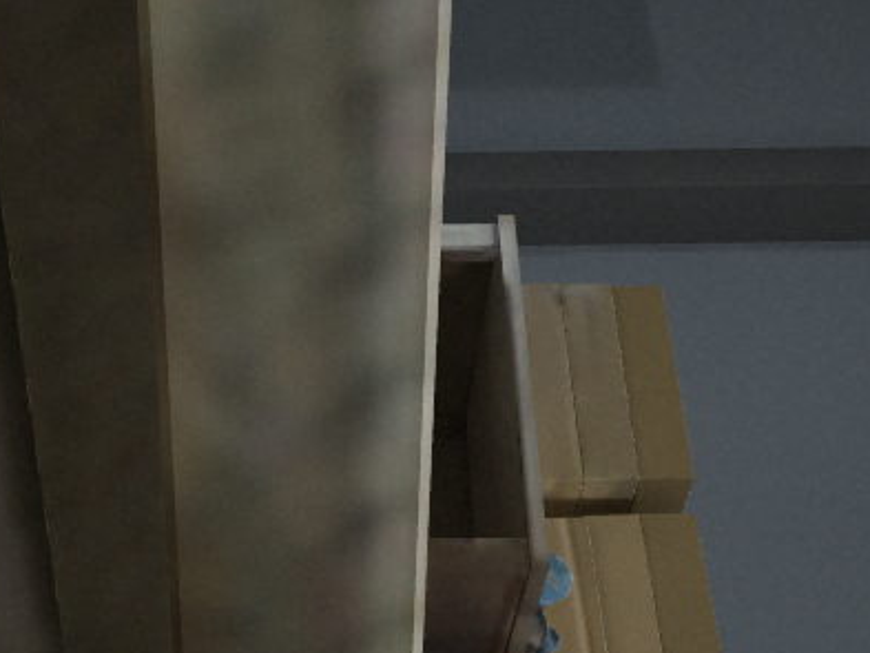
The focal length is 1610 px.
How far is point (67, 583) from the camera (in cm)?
17.1
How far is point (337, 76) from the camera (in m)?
0.091
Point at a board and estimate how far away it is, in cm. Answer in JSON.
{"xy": [335, 140], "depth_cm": 9.3}
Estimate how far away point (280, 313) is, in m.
0.099
